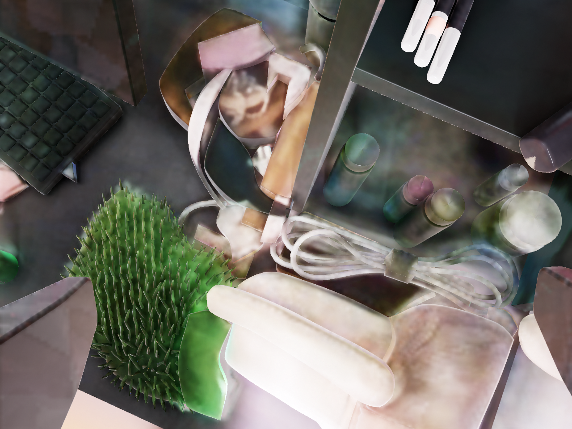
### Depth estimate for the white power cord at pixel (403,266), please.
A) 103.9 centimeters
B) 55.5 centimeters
B)

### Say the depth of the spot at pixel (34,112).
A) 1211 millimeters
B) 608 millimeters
B)

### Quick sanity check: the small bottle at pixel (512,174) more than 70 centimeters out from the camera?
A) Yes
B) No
B)

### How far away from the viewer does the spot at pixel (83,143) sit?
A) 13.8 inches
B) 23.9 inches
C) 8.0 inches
B)

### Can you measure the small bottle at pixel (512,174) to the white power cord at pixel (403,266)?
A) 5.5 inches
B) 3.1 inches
A)

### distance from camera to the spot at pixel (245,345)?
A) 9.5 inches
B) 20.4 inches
B)

